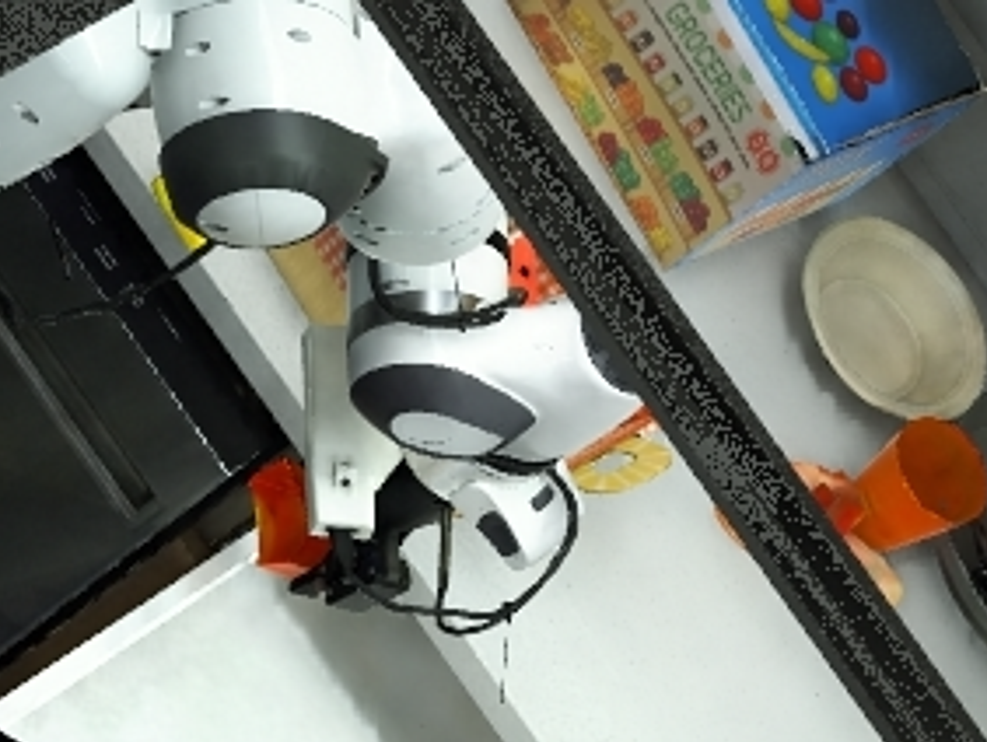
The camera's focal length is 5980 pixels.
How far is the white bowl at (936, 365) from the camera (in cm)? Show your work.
Actual size ≈ 15.7 cm
Opposite edges: (814, 241), (972, 400)
Size in the image = √((972 − 814)² + (400 − 241)²) = 224 px
Distance = focal length × actual size / size in the image = 5980 × 15.7 / 224 = 419.1 cm
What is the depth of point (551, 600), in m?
3.907
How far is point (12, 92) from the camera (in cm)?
311.1
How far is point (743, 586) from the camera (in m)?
4.007
